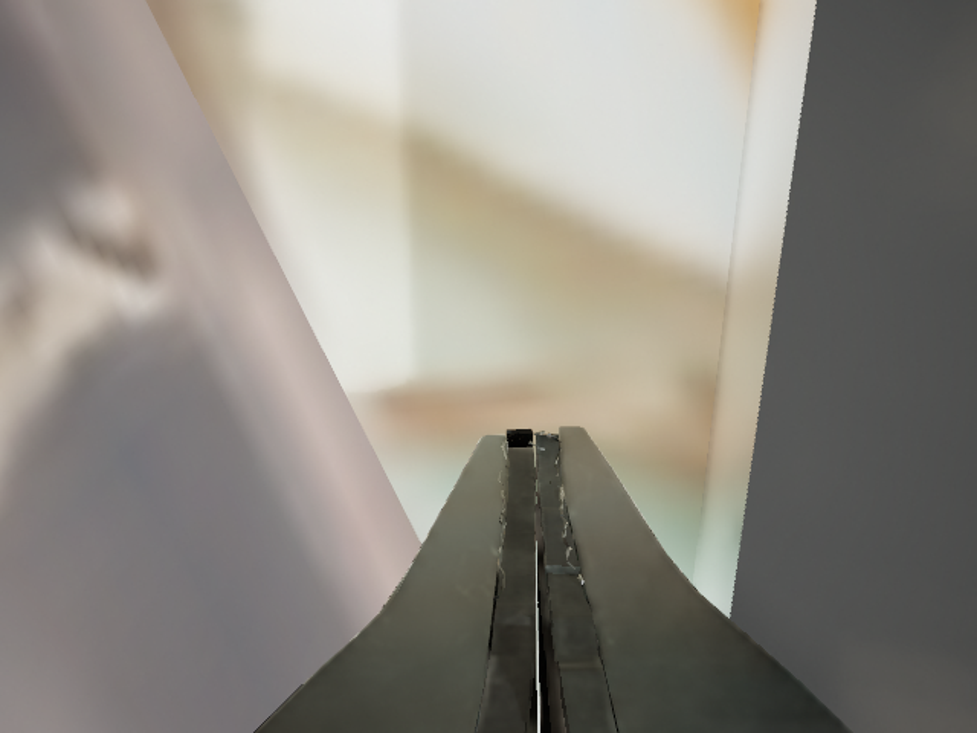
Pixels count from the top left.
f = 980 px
<question>From the fingertips, how far forward (along the gripper axis) is the point at (753,121)? I need it in metres. Format: JSON</question>
<answer>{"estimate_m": 0.012}</answer>
<question>left or right for the point at (753,121)
Format: JSON</question>
<answer>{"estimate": "right"}</answer>
<question>Measure how far the point at (770,43) is from the gripper's fingertips. I need it in metres. Format: JSON</question>
<answer>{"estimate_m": 0.048}</answer>
